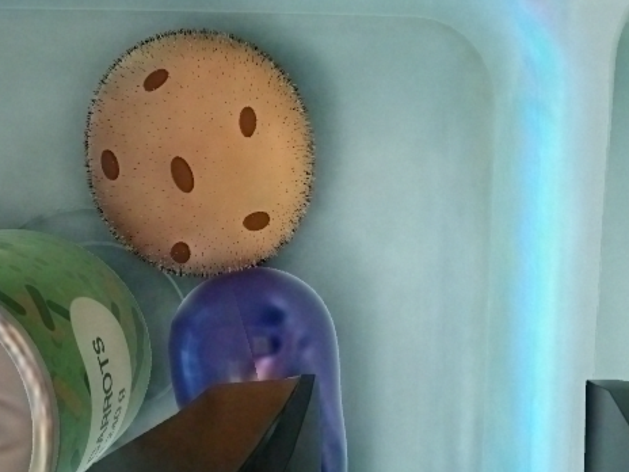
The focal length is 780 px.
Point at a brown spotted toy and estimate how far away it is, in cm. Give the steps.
Pixel: (233, 156)
Edges: (172, 32), (226, 272)
Size in the image = sqrt((226 - 172)^2 + (272 - 32)^2) = 246 px
Physical size: about 5.3 cm
Distance from the camera = focal length * physical size / size in the image = 780 * 5.3 / 246 = 16.8 cm
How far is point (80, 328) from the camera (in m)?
0.162
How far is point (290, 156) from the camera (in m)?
0.170
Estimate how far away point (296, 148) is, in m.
0.170
